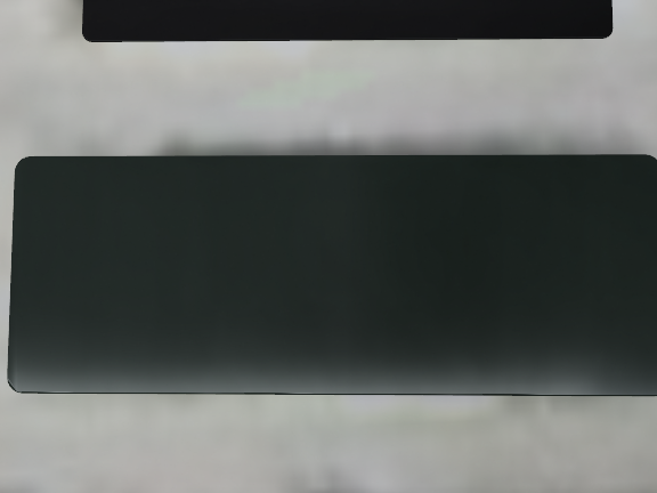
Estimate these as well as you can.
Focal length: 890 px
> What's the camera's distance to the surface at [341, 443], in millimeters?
About 80 millimeters
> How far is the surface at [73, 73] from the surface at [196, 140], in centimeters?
About 1.3 centimeters
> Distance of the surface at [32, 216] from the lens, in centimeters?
About 8.2 centimeters
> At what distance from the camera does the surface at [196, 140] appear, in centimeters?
About 8.3 centimeters
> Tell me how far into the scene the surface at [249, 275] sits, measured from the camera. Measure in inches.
About 3.2 inches
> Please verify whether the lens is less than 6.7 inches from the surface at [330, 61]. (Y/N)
Y
